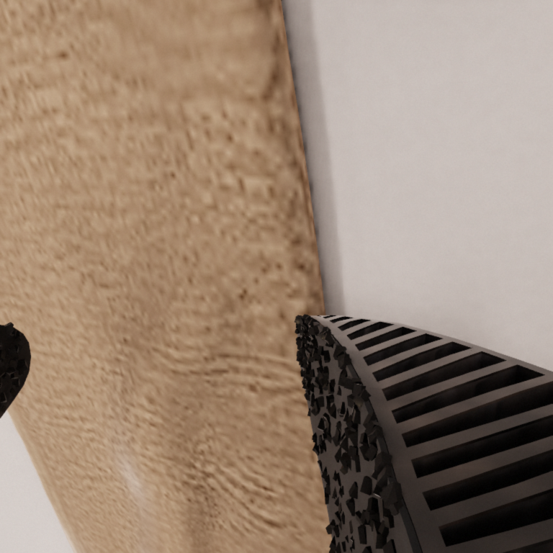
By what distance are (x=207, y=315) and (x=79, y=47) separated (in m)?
0.070

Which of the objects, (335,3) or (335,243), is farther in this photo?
(335,243)

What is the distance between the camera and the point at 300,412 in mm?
142

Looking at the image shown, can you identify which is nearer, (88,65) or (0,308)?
(88,65)

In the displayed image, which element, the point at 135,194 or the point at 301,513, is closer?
the point at 135,194

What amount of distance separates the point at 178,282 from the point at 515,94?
88 mm

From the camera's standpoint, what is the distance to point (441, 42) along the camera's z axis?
89mm

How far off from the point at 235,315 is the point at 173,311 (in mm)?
21

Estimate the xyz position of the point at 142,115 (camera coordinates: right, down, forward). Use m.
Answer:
(-0.030, -0.036, 0.120)

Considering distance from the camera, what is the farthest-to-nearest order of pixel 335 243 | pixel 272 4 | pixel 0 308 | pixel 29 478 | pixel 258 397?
pixel 29 478, pixel 0 308, pixel 258 397, pixel 335 243, pixel 272 4

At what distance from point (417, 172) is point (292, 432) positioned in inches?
3.20

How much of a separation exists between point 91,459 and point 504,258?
0.610ft

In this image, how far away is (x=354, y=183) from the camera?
109 millimetres

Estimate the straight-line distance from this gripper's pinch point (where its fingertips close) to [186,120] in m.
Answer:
0.048

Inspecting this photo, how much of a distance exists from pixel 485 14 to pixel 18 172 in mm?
128

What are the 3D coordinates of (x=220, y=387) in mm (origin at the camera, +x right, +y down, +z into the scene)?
(-16, 32, 153)

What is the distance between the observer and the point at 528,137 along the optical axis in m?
0.089

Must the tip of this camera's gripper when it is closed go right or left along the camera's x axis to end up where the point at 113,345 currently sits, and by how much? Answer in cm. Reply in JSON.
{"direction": "left", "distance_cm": 3.4}

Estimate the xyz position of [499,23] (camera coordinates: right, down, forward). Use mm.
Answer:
(35, -40, 84)

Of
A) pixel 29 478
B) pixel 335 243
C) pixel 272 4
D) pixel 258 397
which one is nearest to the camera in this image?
pixel 272 4

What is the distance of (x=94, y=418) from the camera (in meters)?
0.201

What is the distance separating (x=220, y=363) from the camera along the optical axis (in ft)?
0.482

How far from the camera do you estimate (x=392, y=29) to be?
0.092m

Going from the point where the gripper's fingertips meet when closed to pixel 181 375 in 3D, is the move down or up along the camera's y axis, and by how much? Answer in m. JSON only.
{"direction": "down", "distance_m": 0.022}

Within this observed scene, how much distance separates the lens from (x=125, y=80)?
118 mm

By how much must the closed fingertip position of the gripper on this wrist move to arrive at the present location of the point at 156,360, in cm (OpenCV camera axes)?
(-1.8, 1.8, 7.0)

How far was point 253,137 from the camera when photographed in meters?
0.108
